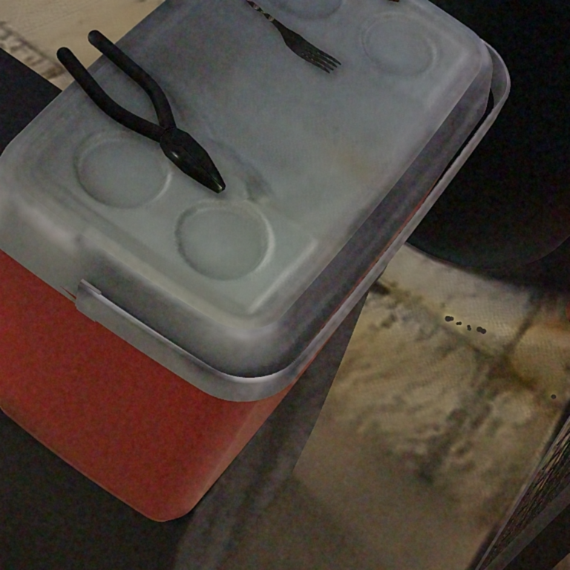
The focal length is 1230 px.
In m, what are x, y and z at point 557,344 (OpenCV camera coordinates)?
(0.489, 0.107, 2.216)

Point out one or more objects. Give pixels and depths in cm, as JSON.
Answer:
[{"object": "black pliers", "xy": [211, 177], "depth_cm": 96.7}]

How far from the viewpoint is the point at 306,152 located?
1.01 meters

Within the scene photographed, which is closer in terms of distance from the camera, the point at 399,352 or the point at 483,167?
the point at 483,167

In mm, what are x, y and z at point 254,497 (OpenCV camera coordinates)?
(-41, 290, 1680)

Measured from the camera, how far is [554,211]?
208.0 centimetres

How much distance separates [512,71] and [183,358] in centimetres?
103.0

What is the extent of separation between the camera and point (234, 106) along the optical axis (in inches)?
40.36

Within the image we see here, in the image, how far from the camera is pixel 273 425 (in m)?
1.46

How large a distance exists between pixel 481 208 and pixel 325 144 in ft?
3.60

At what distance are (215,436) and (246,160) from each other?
0.746 ft

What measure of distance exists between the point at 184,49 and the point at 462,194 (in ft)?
3.58

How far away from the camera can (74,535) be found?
1.44 metres

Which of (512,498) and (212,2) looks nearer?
(212,2)

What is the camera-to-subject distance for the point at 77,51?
234.4 centimetres

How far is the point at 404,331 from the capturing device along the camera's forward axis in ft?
7.09

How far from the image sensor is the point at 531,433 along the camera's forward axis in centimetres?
210.4

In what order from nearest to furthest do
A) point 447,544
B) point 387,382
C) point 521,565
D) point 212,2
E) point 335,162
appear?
point 335,162
point 212,2
point 521,565
point 447,544
point 387,382
